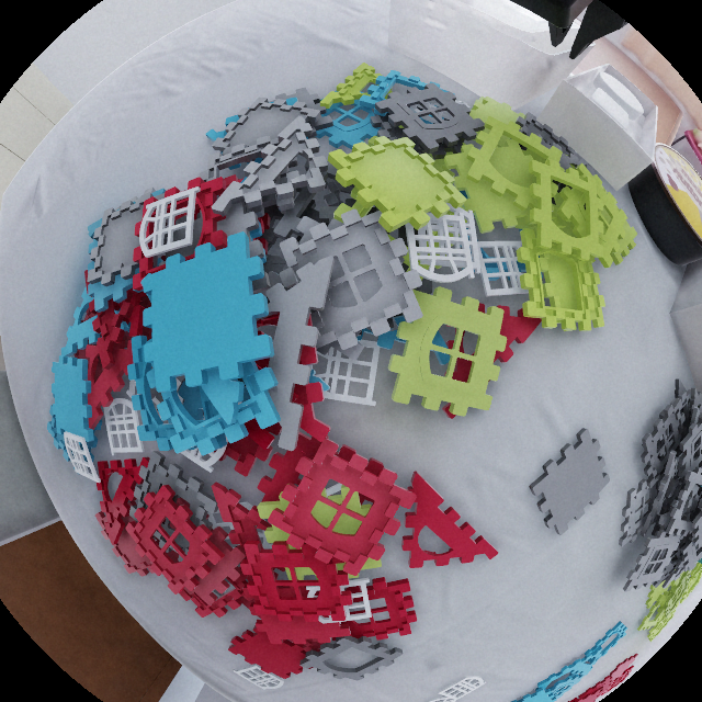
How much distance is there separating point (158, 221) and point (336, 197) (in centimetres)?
9.1

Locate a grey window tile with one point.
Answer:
(358,235)

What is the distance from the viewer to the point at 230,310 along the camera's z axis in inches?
3.74

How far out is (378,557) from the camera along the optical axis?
0.359 ft

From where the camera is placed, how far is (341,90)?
14.3cm

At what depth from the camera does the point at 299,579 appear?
0.386 feet

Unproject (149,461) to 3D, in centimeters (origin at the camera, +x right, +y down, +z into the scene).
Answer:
(-11.1, 6.1, 13.0)

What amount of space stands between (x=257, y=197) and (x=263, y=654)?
0.888 ft

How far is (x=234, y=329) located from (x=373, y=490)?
8.8cm

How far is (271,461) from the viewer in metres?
0.13

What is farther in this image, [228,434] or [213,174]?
[213,174]

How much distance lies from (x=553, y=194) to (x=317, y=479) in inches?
7.44

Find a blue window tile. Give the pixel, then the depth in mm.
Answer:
(336, 140), 144 mm

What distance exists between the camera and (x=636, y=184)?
0.13m

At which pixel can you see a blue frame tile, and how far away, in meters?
(206, 438), 0.100 meters

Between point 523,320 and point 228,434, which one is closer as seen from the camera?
point 228,434

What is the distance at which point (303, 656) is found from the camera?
0.386 ft

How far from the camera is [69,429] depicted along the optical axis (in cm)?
12.2

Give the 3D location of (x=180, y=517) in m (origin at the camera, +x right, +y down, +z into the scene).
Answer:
(-0.087, 0.085, 0.117)

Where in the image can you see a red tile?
(305, 607)

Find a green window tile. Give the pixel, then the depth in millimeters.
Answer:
[415, 380], 124 millimeters

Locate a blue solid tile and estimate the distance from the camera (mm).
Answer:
(204, 310), 96 mm
